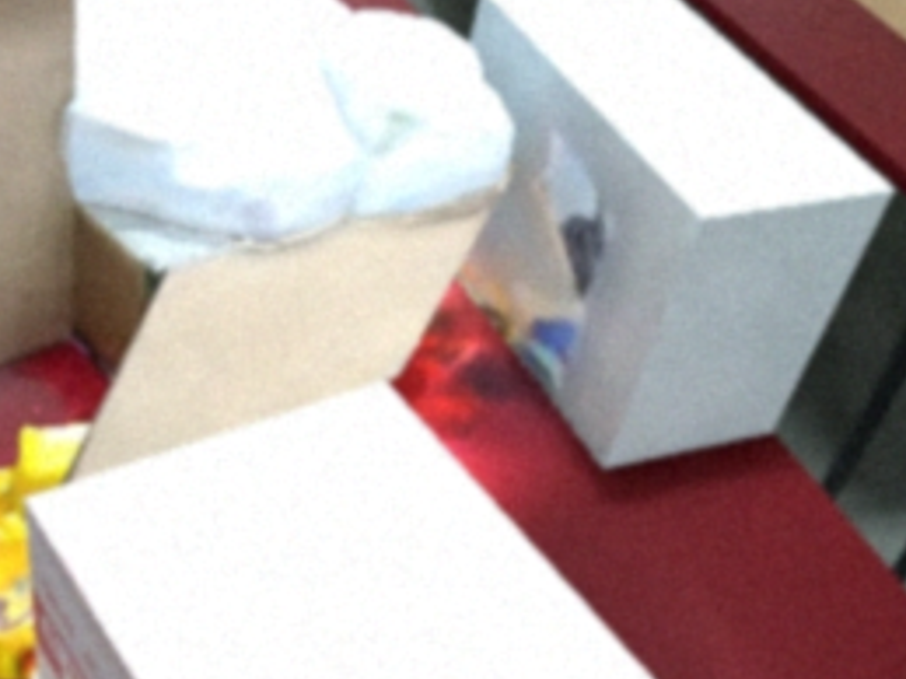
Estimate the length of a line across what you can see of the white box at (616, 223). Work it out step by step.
Actual size ~ 35.2 cm
Edges: (511, 344), (754, 66)
Size in the image = sqrt((754 - 511)**2 + (344 - 66)**2) = 369 px
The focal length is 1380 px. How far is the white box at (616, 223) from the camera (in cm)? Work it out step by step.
Depth = focal length * actual size / size in the image = 1380 * 35.2 / 369 = 131.6 cm
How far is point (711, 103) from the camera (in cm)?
126.1
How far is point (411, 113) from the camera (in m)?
1.242
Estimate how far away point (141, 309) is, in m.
1.218
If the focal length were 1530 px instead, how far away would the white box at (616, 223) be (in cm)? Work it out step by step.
Depth = focal length * actual size / size in the image = 1530 * 35.2 / 369 = 146.0 cm
